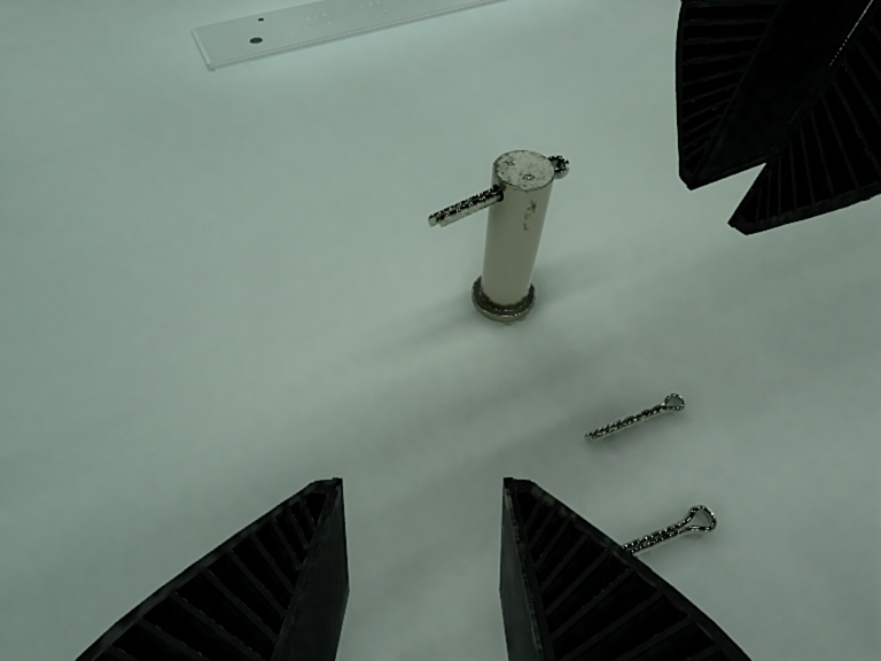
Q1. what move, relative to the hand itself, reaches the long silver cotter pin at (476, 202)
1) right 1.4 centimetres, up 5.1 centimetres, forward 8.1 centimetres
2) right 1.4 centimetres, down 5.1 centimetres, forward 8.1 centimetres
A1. 1

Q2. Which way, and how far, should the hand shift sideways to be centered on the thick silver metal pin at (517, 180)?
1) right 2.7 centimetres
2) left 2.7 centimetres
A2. 1

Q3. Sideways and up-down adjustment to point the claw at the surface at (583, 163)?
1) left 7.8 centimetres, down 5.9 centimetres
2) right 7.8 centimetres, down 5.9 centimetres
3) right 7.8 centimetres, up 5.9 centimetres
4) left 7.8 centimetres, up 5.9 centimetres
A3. 3

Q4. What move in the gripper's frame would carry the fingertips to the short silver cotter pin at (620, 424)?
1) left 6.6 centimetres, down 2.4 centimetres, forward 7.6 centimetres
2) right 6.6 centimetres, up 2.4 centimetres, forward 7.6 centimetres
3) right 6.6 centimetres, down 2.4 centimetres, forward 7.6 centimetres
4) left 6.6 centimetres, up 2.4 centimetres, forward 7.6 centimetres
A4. 3

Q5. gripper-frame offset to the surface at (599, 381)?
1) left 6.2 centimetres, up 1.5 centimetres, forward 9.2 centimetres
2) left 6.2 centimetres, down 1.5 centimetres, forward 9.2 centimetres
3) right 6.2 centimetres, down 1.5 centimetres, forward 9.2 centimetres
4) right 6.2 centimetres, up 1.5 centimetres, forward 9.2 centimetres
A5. 3

